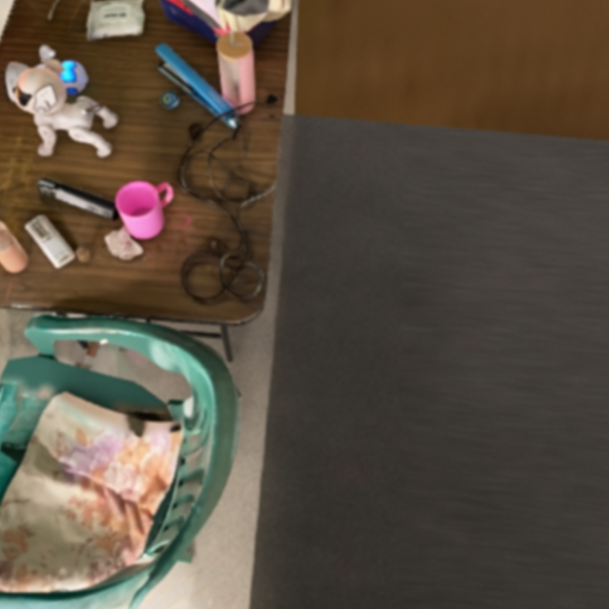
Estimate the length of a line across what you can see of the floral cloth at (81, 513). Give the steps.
Physical size ~ 29.9 cm
Opposite edges: (12, 478), (145, 546)
Size in pixels = sqrt((145 - 12)**2 + (546 - 478)**2) = 149 px
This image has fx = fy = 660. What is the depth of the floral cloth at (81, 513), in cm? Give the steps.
Depth = focal length * physical size / size in pixels = 660 * 29.9 / 149 = 132.4 cm
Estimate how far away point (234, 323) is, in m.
1.286
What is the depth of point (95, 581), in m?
1.214
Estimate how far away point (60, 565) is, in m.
1.223
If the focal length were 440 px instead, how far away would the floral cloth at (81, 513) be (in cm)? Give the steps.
Depth = focal length * physical size / size in pixels = 440 * 29.9 / 149 = 88.3 cm
